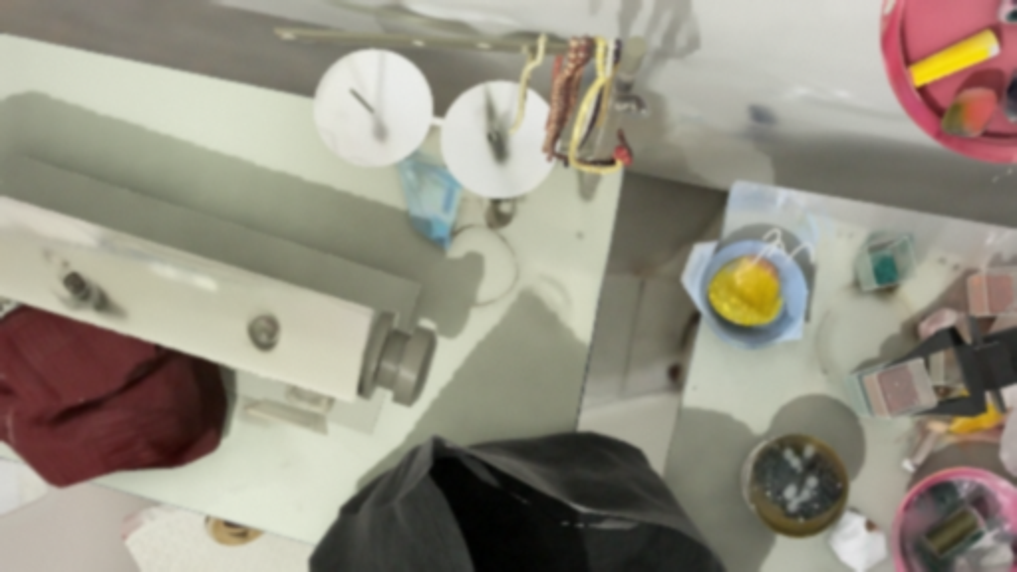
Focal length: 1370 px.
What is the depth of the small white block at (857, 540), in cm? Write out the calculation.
True size ≈ 6.5 cm
Opposite edges: (836, 526), (883, 559)
Size in pixels = √((883 − 836)² + (559 − 526)²) = 57 px
Depth = focal length × true size / size in pixels = 1370 × 6.5 / 57 = 156.2 cm
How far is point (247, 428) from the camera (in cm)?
150.1
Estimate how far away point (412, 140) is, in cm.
144.5
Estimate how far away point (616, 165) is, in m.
1.239
